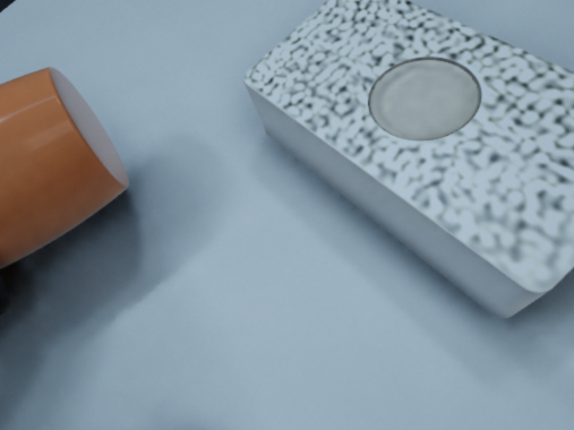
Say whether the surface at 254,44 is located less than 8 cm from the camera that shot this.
no
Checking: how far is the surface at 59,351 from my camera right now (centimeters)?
9.9 cm
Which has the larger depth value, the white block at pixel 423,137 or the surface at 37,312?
the surface at 37,312
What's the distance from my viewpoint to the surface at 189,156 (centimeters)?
11.6 cm
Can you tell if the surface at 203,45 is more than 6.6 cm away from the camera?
yes
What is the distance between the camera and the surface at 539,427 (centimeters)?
7.7 cm
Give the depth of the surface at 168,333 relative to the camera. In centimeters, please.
9.6 cm
